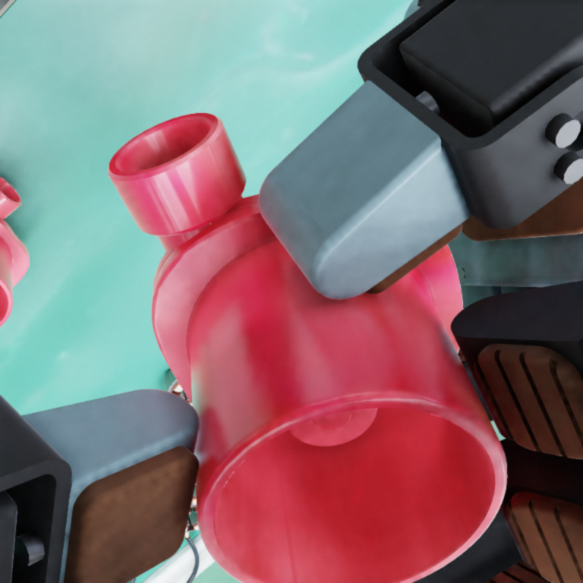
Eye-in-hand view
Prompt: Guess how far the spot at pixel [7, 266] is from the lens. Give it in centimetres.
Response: Relative to the camera, the spot at pixel [7, 266] sits at a depth of 35.4 cm.

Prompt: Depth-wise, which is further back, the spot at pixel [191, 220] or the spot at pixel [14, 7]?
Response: Of the spot at pixel [191, 220] and the spot at pixel [14, 7], the more distant from the viewpoint is the spot at pixel [14, 7].

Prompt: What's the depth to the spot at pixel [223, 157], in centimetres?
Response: The camera is separated from the spot at pixel [223, 157] by 11.2 cm.

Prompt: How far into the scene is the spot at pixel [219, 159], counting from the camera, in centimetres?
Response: The spot at pixel [219, 159] sits 11.1 cm from the camera.

